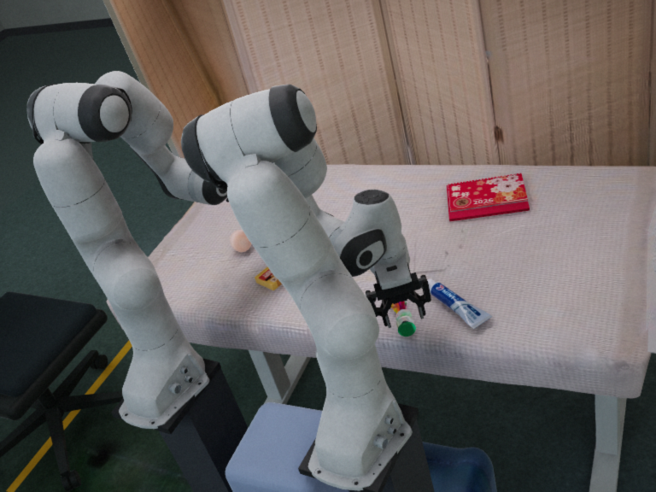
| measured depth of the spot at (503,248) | 1.81 m |
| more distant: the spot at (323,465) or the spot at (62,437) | the spot at (62,437) |
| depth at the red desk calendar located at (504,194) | 1.97 m |
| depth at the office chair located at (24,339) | 2.49 m |
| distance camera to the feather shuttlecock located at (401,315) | 1.67 m |
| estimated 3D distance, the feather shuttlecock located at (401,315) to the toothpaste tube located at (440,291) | 0.11 m |
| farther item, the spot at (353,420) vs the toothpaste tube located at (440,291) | the toothpaste tube located at (440,291) |
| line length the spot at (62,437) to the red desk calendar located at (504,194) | 1.77 m |
